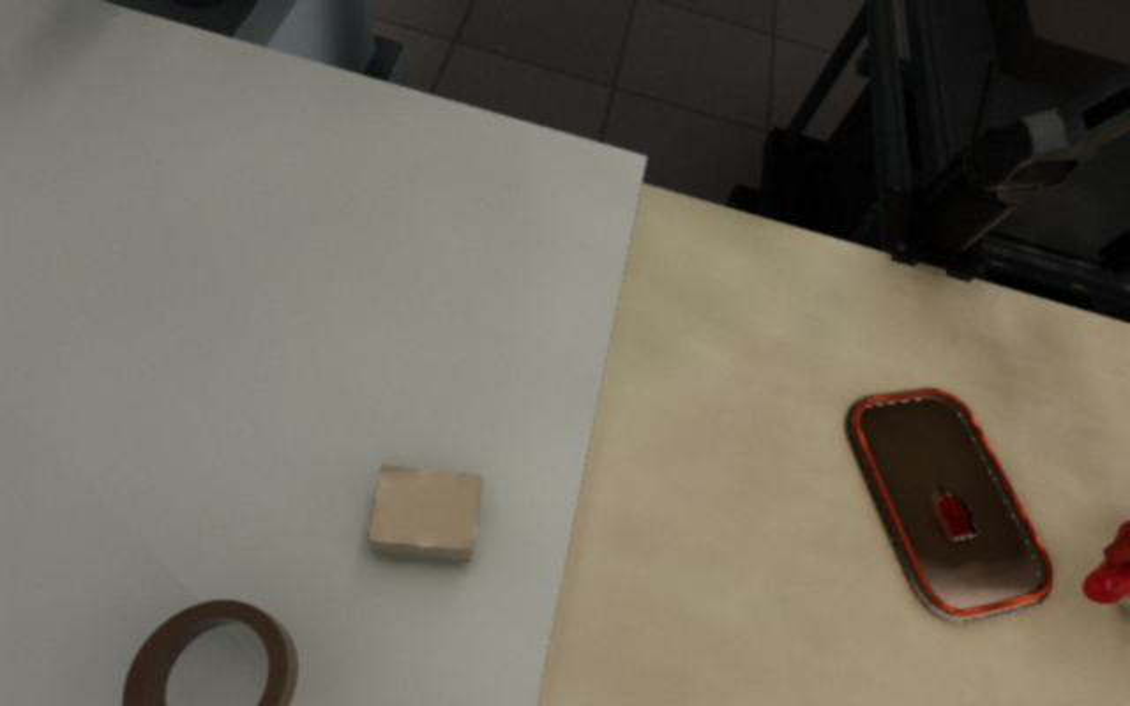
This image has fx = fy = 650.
How much distance separates the camera from the dark lid?
Answer:
62.8 cm
I'm curious how wide the small rectangular block is.
Answer:
8.1 cm
From the camera, how far is the red sausage?
Answer:
51.8 cm
